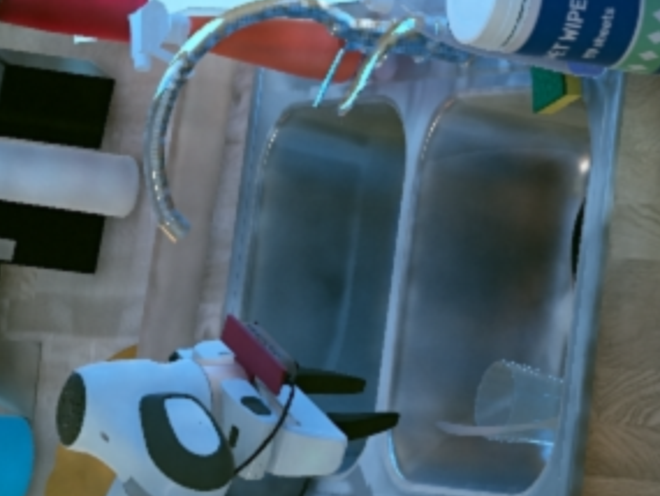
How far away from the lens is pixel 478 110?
417.3 centimetres

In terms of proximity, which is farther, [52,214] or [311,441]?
[52,214]

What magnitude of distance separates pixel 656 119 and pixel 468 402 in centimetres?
53.9

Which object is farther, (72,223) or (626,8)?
(72,223)

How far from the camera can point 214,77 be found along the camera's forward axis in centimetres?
466.2

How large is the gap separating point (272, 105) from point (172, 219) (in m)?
0.46

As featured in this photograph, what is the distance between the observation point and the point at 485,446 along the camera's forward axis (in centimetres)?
421.7

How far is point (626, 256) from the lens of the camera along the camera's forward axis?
12.477 feet

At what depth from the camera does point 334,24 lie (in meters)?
4.17

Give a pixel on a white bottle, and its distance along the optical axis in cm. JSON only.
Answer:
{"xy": [114, 191], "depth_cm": 487.7}

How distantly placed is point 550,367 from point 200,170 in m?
0.60

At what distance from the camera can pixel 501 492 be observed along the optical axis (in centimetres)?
395.5

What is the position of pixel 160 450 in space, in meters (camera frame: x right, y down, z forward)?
(-0.152, 0.182, 3.728)

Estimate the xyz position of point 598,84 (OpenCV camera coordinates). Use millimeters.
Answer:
(251, -153, 3884)

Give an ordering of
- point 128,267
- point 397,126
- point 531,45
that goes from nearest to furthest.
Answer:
1. point 531,45
2. point 397,126
3. point 128,267

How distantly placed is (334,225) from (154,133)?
0.52 m

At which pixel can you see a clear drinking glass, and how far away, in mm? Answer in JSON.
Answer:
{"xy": [517, 390], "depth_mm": 4080}

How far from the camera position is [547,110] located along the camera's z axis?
12.934 feet

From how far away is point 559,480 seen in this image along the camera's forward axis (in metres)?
3.84
